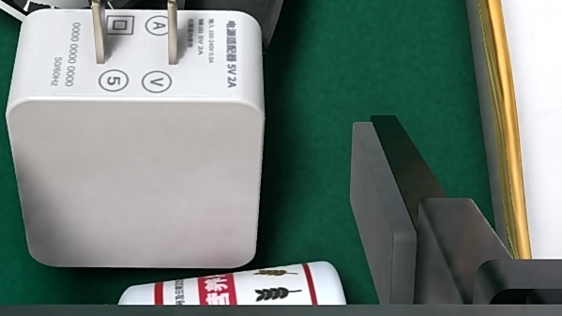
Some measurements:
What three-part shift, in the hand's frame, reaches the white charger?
Left: 0.007 m, then down: 0.015 m, then forward: 0.022 m
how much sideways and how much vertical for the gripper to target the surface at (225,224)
Right: 0.011 m, then down: 0.024 m
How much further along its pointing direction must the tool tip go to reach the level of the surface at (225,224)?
0.027 m
